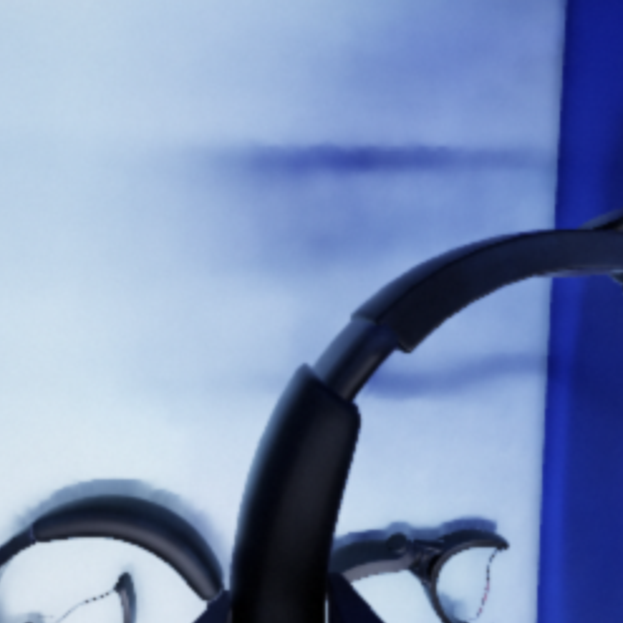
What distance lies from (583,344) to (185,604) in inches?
12.59

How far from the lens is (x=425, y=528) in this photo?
299 mm

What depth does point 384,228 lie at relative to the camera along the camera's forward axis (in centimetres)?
27.7

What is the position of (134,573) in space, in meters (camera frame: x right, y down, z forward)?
(-0.119, 0.169, 0.268)

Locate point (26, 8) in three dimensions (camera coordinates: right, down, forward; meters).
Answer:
(-0.187, -0.200, 0.227)

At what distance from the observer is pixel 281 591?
7.1 cm

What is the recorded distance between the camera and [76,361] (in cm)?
25.1

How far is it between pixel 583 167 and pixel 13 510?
44.3 cm

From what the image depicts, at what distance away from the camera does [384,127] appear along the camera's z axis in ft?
0.891

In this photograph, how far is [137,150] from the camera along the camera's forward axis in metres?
0.246

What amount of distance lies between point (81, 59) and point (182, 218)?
0.401ft

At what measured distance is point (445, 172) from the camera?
28.1 centimetres

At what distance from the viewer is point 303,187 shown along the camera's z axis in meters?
0.266

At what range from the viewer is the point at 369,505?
0.291 meters

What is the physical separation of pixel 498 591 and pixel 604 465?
0.421 feet

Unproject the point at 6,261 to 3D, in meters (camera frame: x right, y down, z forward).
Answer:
(-0.198, -0.037, 0.239)

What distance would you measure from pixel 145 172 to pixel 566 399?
330 mm
